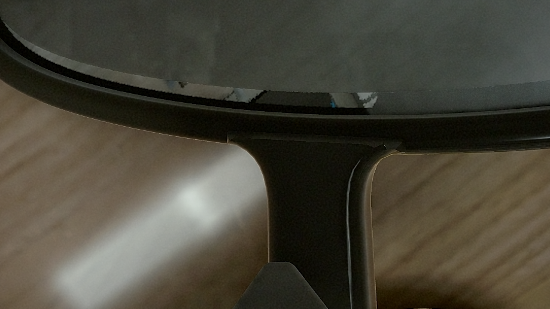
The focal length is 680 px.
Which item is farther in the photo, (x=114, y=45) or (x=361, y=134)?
(x=114, y=45)

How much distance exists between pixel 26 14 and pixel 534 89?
108mm

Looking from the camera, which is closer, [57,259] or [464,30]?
[464,30]

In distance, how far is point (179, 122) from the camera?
14.0 cm

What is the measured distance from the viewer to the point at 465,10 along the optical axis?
11.7cm

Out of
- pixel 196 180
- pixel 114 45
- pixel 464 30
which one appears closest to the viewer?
pixel 464 30

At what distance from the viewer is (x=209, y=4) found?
0.135m

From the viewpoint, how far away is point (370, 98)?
12.7cm

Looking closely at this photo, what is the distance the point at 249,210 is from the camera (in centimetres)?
18.4

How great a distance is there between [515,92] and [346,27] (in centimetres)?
3.2

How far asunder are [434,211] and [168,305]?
3.06 inches

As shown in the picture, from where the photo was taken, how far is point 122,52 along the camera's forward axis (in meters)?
0.145

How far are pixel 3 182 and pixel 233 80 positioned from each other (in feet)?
0.264

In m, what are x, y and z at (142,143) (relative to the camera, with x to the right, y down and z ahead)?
(-0.035, -0.003, 0.179)

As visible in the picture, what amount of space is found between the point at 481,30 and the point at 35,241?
5.10 inches

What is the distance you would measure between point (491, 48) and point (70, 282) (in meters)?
0.129

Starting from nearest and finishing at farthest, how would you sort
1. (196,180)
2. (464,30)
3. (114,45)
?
1. (464,30)
2. (114,45)
3. (196,180)

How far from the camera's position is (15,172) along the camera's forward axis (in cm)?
18.0

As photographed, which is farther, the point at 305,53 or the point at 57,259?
the point at 57,259

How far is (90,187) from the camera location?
0.596ft

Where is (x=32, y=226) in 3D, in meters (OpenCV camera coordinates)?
(-0.065, 0.019, 0.184)

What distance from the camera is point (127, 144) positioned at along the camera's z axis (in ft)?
0.587

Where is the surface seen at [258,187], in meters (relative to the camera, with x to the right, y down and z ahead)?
(-0.004, 0.009, 0.182)
